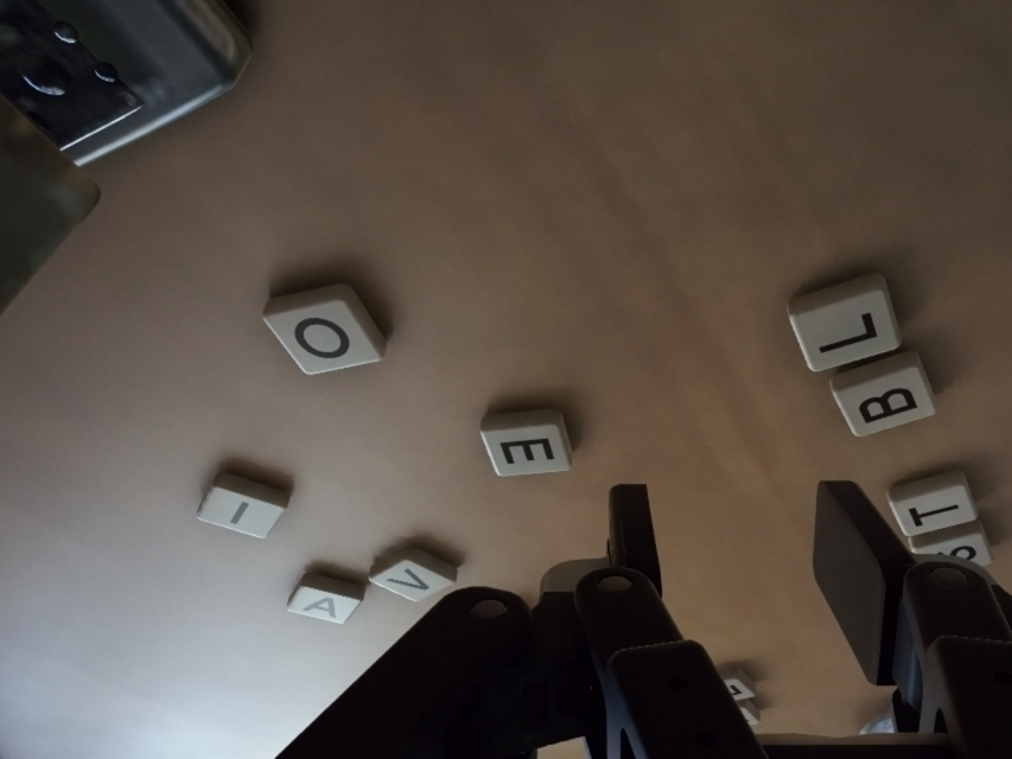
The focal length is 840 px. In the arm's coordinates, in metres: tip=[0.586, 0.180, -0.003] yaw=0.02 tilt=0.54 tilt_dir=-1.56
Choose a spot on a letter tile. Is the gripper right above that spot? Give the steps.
Letter tile: pixel (341, 595)
Going straight down, the gripper lands at: (714, 410)
Offset right in the image: about -0.102 m
Offset up in the image: about -0.077 m
Image right, in the arm's axes = (cos(yaw), sin(yaw)) = (cos(0.02), sin(0.02)) = (1.000, 0.020)
Image up, in the arm's axes = (-sin(yaw), cos(yaw)) = (-0.020, 1.000)
Move = offset right * image right + offset up * image up = -0.102 * (1.000, 0.020) + (-0.077) * (-0.020, 1.000) = (-0.100, -0.079) m
Goal = tip + move = (0.586, 0.180) + (-0.100, -0.079) = (0.486, 0.101) m
Distance to move = sqrt((-0.100)^2 + (-0.079)^2) = 0.127 m
Lined up (within 0.02 m)? 0.127 >= 0.02, so no
